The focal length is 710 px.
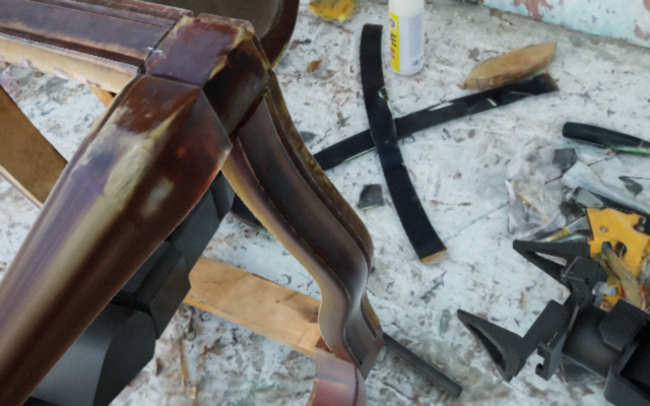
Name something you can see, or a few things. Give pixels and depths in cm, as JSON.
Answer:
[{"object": "glue bottle", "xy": [400, 14], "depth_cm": 107.3}, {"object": "tan pointed chunk", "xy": [522, 58], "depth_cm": 114.5}, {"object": "black handled screwdriver", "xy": [604, 136], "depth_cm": 103.1}, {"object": "black strap", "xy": [482, 103], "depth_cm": 111.9}]

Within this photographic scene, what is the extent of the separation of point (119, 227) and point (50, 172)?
0.57 m

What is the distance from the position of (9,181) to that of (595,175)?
0.80m

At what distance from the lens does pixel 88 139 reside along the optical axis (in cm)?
40.7

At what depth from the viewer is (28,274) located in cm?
38.1

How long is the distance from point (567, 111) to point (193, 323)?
2.131 feet

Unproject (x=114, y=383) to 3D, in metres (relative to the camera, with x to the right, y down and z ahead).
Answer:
(-0.203, 0.173, 0.678)

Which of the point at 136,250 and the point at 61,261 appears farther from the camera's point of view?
the point at 136,250

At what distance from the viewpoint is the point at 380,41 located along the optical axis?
1229 millimetres

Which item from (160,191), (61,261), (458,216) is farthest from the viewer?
(458,216)

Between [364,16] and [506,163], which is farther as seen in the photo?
[364,16]

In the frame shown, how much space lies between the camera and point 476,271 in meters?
0.95

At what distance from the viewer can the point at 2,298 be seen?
38.3 cm

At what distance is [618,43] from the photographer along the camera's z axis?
116.8 centimetres

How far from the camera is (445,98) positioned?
44.93 inches

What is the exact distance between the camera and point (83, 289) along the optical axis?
388 millimetres

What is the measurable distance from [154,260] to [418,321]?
14.34 inches

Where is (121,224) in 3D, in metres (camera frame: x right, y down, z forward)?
(-0.112, 0.012, 0.389)
